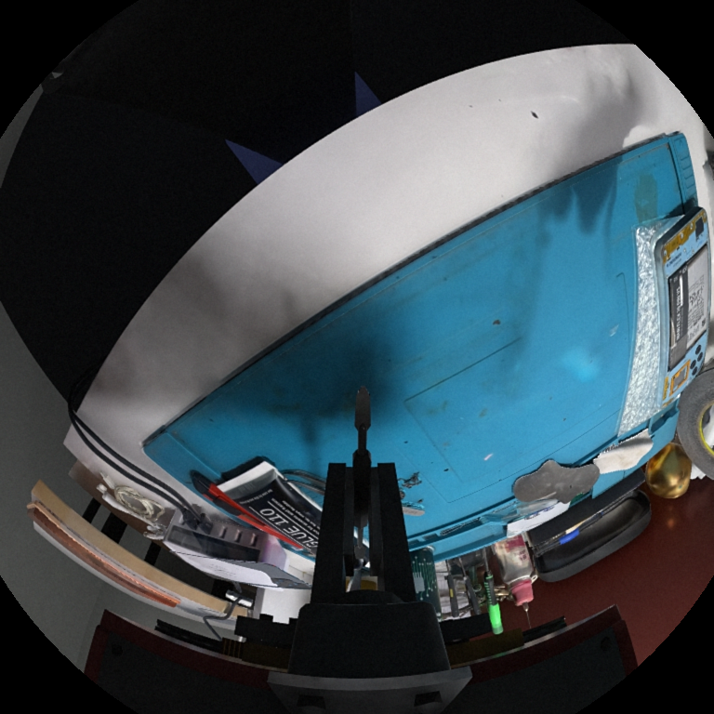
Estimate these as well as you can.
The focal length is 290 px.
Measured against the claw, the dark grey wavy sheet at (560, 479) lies right.
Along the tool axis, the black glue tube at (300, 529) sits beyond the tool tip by 3 centimeters.
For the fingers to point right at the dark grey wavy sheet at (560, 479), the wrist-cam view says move down.
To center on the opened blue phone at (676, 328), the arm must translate right.
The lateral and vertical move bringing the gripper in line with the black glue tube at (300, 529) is 4 centimeters to the left and 11 centimeters down.
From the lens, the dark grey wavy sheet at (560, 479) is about 19 centimeters away.
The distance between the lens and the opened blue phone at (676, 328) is 11 centimeters.
